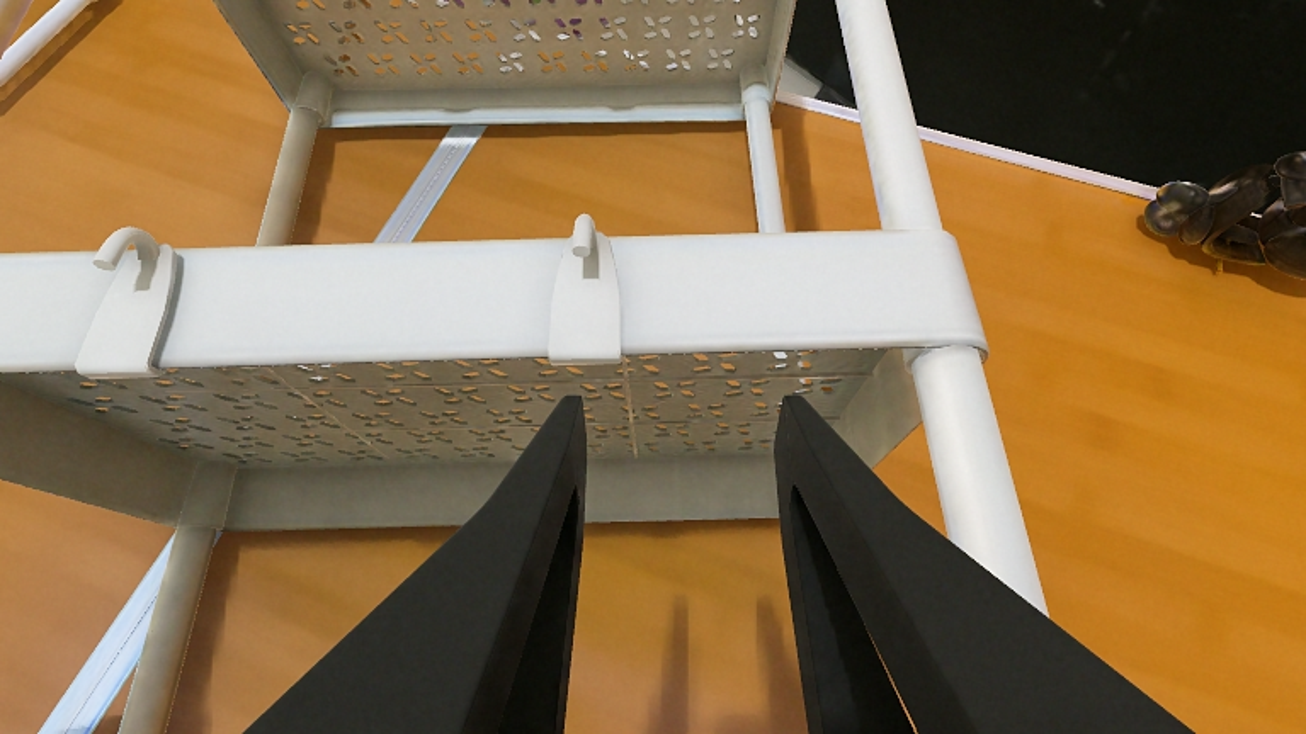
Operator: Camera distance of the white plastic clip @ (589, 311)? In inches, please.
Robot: Approx. 6.0 in.
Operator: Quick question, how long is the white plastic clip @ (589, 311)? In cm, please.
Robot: Approx. 3.6 cm.
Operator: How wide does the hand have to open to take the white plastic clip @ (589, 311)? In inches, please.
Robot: Approx. 0.6 in.
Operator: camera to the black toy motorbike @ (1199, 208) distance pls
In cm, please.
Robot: Approx. 37.2 cm.
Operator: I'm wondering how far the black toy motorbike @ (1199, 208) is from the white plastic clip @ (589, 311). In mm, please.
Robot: Approx. 406 mm.
